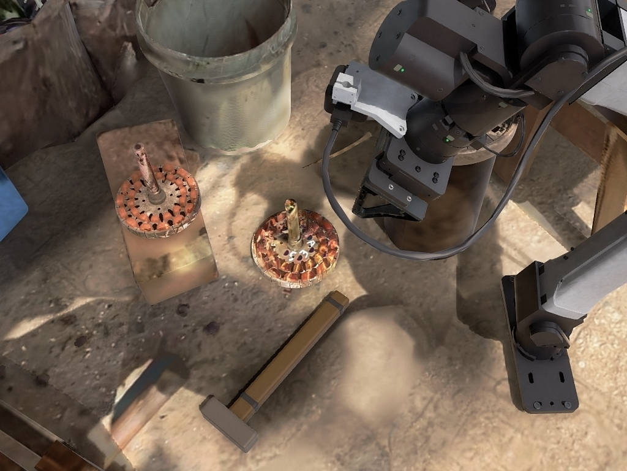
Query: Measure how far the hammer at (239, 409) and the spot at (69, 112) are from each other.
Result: about 0.580 m
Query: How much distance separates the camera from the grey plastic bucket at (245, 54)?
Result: about 0.948 m
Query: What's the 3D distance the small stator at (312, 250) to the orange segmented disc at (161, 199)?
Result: about 0.235 m
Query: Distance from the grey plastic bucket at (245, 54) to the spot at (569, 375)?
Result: about 0.613 m
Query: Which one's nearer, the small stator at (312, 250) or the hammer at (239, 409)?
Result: the hammer
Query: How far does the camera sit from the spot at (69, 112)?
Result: about 1.131 m
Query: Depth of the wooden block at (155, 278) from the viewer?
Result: about 0.951 m
